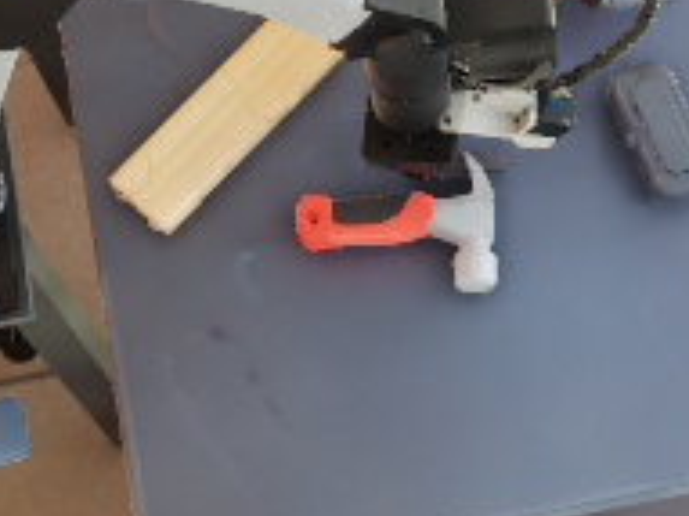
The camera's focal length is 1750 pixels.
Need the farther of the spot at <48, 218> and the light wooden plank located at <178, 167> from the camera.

the spot at <48, 218>

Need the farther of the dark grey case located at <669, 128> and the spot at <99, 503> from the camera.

the spot at <99, 503>

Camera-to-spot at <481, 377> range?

129cm

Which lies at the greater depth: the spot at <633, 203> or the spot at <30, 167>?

the spot at <30, 167>

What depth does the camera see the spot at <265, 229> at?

134cm

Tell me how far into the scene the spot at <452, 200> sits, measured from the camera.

131cm

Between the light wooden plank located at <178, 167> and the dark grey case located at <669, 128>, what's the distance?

37cm

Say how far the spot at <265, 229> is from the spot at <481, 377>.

20cm

